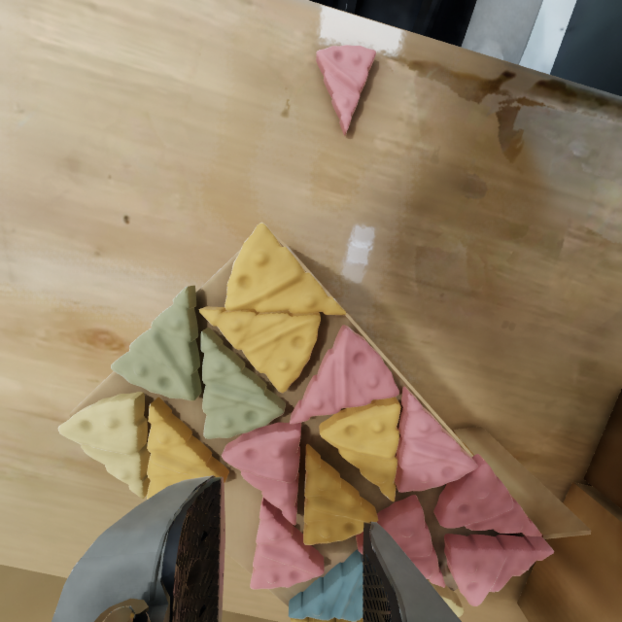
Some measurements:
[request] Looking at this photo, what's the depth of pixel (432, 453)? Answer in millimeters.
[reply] The camera is 118 mm from pixel (432, 453).
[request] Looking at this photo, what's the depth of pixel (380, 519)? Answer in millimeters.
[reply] The camera is 130 mm from pixel (380, 519).
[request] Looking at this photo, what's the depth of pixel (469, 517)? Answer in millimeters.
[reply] The camera is 125 mm from pixel (469, 517).
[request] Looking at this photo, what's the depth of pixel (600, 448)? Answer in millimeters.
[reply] The camera is 223 mm from pixel (600, 448).
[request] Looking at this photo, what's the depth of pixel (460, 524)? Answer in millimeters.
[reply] The camera is 125 mm from pixel (460, 524).
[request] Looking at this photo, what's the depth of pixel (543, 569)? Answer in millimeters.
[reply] The camera is 237 mm from pixel (543, 569).
